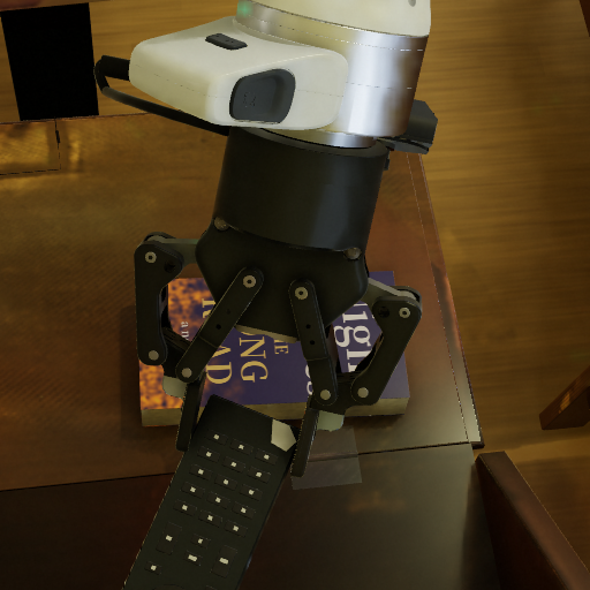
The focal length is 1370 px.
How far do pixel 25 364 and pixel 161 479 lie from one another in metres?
0.136

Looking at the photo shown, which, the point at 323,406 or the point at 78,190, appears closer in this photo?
the point at 323,406

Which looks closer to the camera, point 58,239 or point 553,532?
point 553,532

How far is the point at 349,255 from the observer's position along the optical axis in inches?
25.50

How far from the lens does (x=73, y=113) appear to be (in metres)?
1.568

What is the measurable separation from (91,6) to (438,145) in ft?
1.943

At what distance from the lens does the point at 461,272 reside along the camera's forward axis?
2.004 meters

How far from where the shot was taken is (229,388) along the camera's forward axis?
0.976m

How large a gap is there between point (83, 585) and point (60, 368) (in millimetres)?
165

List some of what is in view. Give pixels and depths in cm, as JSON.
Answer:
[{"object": "black remote control", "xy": [233, 449], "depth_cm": 68.5}]

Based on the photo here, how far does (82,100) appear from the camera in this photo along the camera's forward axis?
1.548 m

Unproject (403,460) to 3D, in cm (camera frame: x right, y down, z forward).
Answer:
(7.9, 11.9, 99.2)

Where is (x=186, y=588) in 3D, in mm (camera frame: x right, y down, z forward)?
(-52, 140, 657)

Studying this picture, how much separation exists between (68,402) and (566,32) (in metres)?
1.451

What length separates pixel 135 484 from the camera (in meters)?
0.969

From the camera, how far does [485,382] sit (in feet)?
6.323

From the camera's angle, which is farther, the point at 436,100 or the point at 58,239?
the point at 436,100

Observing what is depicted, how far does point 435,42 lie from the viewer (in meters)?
2.190
